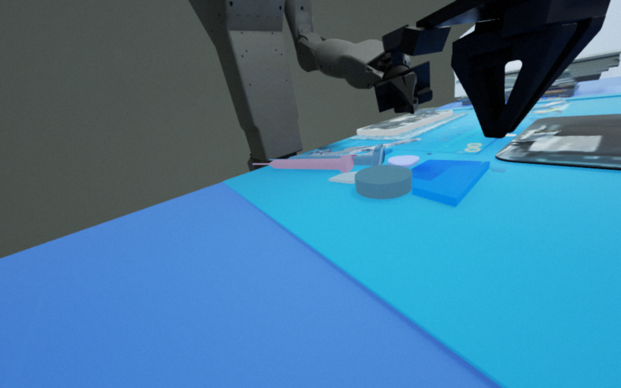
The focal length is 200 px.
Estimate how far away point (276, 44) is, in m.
0.645
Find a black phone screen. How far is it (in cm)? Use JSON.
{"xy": [569, 137], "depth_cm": 14.1}
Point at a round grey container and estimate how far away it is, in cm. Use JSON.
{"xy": [380, 187], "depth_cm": 11.2}
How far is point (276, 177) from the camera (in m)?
0.194
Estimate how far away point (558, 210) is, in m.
0.081
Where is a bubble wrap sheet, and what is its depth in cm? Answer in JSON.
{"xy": [420, 131], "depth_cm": 24.4}
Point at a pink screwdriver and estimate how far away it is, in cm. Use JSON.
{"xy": [308, 163], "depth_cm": 18.9}
